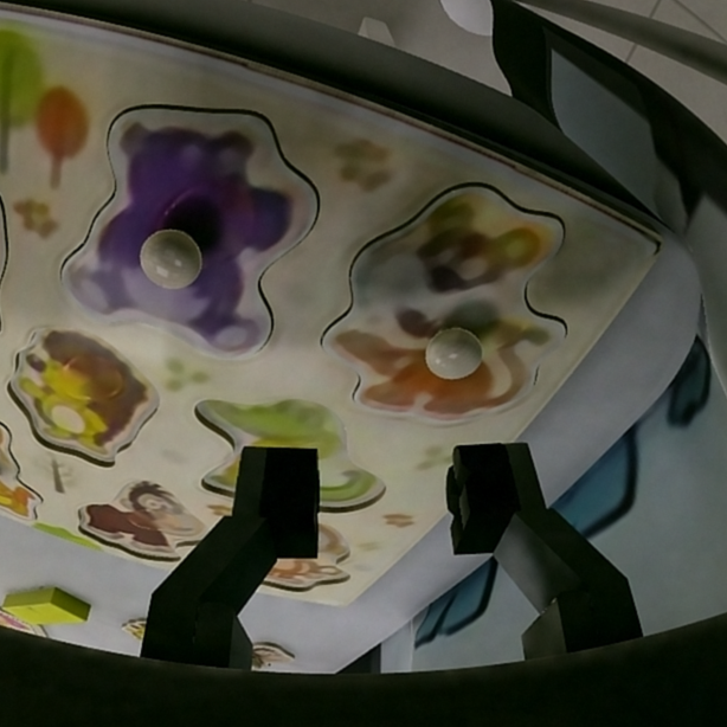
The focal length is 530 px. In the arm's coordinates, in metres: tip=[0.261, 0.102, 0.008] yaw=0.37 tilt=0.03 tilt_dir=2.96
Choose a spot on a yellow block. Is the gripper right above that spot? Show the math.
Yellow block: pixel (63, 606)
Where the gripper would land: (380, 358)
Gap right in the image ≈ -0.186 m
Gap up in the image ≈ -0.223 m
Image right, in the arm's axes = (cos(yaw), sin(yaw)) = (cos(0.37), sin(0.37)) = (0.932, 0.362)
Image up, in the arm's axes = (-sin(yaw), cos(yaw)) = (-0.362, 0.932)
Move = gap right × image right + gap up × image up = -0.186 × (0.932, 0.362) + (-0.223) × (-0.362, 0.932) = (-0.093, -0.275) m
Goal = tip + move = (0.261, 0.102) + (-0.093, -0.275) = (0.168, -0.173) m
Length of the move = √((-0.093)² + (-0.275)²) = 0.290 m
Lined up (within 0.02 m)? 0.290 ≥ 0.02, so no
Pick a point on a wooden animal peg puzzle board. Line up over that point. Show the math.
Wooden animal peg puzzle board: pixel (44, 87)
Where the gripper would land: (380, 358)
Gap right in the image ≈ -0.070 m
Gap up in the image ≈ 0.070 m
Image right, in the arm's axes = (cos(yaw), sin(yaw)) = (cos(0.37), sin(0.37)) = (0.932, 0.362)
Image up, in the arm's axes = (-sin(yaw), cos(yaw)) = (-0.362, 0.932)
Move = gap right × image right + gap up × image up = -0.070 × (0.932, 0.362) + 0.070 × (-0.362, 0.932) = (-0.091, 0.040) m
Goal = tip + move = (0.261, 0.102) + (-0.091, 0.040) = (0.170, 0.142) m
Length of the move = √((-0.091)² + 0.040²) = 0.099 m
Lined up before the move (within 0.02 m)? 0.099 ≥ 0.02, so no
